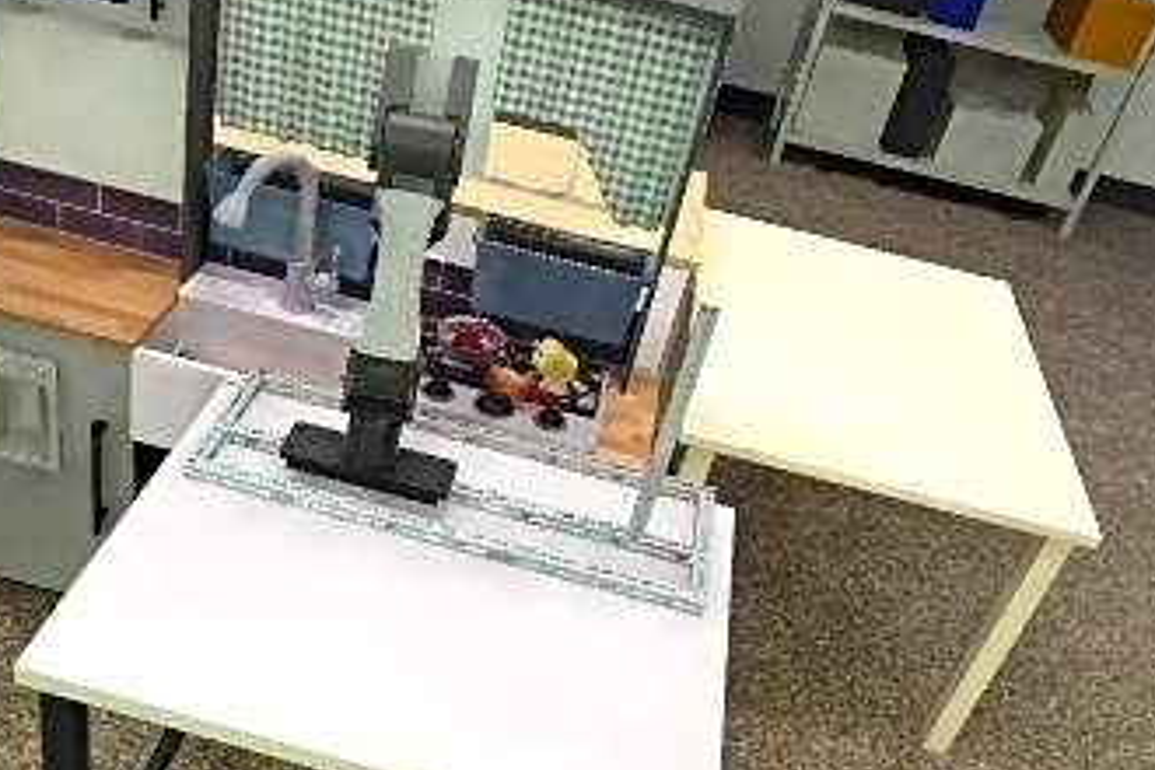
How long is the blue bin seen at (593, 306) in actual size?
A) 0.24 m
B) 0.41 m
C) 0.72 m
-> A) 0.24 m
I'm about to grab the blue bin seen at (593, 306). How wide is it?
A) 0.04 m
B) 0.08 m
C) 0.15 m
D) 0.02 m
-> C) 0.15 m
